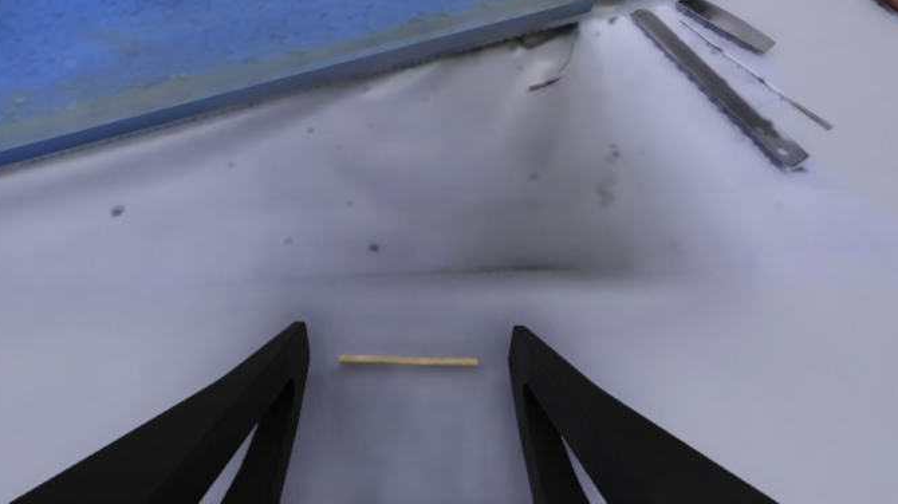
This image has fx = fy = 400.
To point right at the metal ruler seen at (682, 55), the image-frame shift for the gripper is up.
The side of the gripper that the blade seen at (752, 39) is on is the right.
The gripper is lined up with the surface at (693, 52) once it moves one hundred eleven millimetres to the right and sixty-nine millimetres up.
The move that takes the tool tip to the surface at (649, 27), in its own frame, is ninety-six millimetres to the right, seventy-eight millimetres up and ninety-nine millimetres forward.
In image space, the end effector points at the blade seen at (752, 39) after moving up.
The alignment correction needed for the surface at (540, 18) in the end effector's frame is fifty-two millimetres to the right and eighty-one millimetres up.
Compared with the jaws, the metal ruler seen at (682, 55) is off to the right.
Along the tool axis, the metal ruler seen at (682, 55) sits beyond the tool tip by eighty-eight millimetres.
